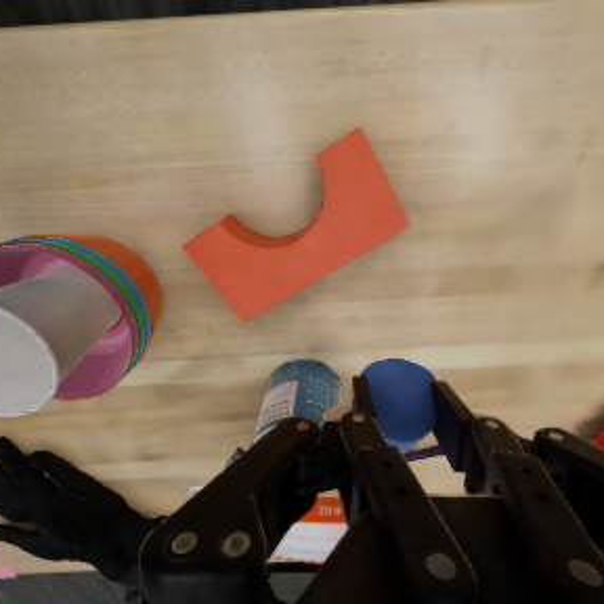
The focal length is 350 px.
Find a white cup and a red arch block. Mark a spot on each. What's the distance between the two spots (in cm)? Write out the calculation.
White cup: at (17, 351), depth ≈ 24.4 cm
Red arch block: at (365, 193), depth ≈ 23.7 cm
Offset in the image plane ≈ 26.8 cm
Depth offset = 24.4 - 23.7 = 0.7 cm
Total distance = sqrt(offset in the image plane^2 + depth offset^2) = sqrt(26.8^2 + 0.7^2) = 26.8 cm
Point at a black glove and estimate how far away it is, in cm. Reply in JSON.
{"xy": [101, 533], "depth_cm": 40.3}
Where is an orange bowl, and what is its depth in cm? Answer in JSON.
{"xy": [114, 254], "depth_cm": 25.1}
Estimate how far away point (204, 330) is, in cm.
32.1
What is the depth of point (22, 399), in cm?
21.9
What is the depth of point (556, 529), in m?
0.07
